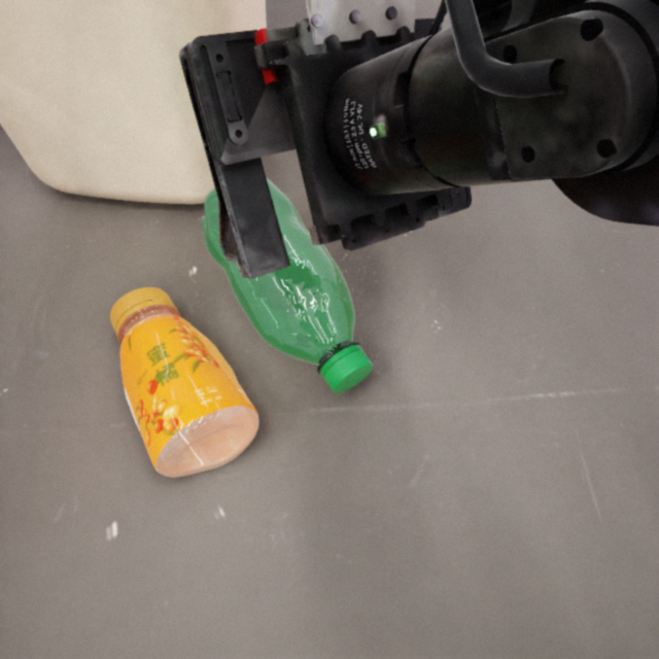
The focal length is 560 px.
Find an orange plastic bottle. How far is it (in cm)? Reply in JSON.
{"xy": [163, 384], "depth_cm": 30.5}
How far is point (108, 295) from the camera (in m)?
0.41
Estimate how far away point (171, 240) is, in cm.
43.5
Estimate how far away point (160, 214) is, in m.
0.45
